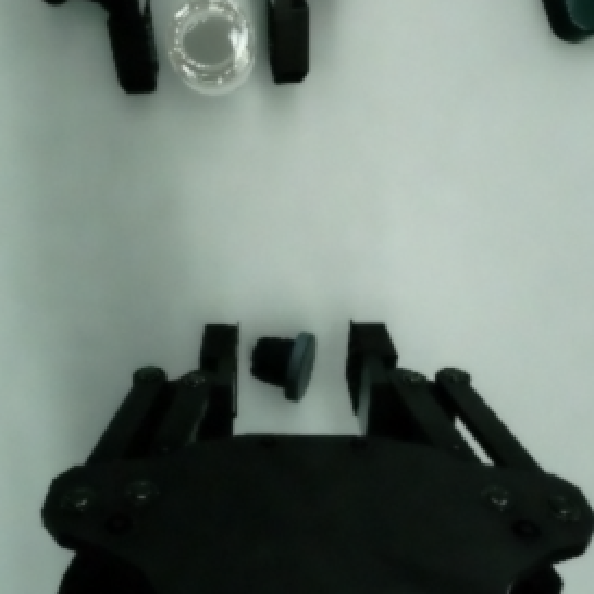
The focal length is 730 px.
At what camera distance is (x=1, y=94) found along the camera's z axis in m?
0.188

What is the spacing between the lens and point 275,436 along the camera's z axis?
0.450ft

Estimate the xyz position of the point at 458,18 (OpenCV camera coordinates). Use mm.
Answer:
(43, -75, 193)

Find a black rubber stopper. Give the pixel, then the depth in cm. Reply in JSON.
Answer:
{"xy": [273, 366], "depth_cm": 19.3}

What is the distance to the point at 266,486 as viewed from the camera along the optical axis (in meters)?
0.125

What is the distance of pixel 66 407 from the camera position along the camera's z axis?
206mm

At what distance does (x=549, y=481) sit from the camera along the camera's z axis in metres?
0.131

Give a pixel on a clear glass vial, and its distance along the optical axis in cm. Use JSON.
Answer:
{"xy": [201, 53], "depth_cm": 18.9}

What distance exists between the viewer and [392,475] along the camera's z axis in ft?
0.425

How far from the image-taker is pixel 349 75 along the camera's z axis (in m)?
0.194

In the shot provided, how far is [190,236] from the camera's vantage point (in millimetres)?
199

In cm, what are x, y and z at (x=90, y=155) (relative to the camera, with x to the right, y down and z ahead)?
(-5.7, -3.9, 19.3)
